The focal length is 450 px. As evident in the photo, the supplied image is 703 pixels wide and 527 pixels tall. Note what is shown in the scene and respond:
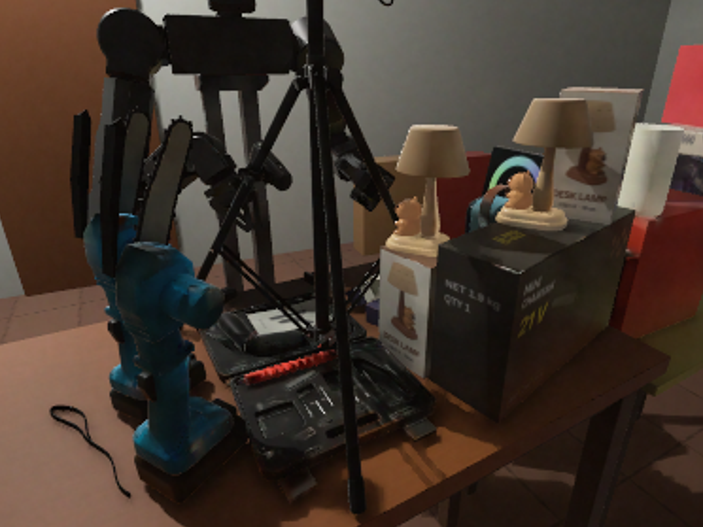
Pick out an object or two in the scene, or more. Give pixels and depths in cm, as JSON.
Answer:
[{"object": "black box", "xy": [492, 327], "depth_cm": 55.5}, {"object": "table lamp box", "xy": [407, 289], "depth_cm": 66.0}, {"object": "black ring light stand", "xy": [327, 210], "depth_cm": 51.9}]

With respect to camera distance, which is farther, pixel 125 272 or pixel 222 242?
pixel 222 242

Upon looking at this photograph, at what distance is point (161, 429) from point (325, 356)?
0.871 feet

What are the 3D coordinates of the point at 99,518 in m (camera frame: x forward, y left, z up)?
(0.488, 0.261, -0.265)

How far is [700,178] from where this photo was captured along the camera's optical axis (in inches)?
39.34

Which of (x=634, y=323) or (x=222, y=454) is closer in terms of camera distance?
(x=222, y=454)

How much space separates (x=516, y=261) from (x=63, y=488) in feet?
1.89

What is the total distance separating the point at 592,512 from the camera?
0.84 metres

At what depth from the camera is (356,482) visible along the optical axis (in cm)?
47.5

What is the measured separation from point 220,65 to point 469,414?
879mm

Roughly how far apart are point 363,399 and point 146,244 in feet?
1.12

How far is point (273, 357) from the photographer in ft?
2.34

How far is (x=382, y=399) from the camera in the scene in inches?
24.36

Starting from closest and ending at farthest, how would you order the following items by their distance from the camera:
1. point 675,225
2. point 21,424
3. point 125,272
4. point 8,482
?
point 125,272 < point 8,482 < point 21,424 < point 675,225

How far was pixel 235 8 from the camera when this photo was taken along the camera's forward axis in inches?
36.79

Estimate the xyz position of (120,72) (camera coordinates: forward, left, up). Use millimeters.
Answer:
(943, 467, 387)

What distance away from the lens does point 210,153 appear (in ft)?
2.79

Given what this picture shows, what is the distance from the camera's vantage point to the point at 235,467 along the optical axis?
1.780 feet
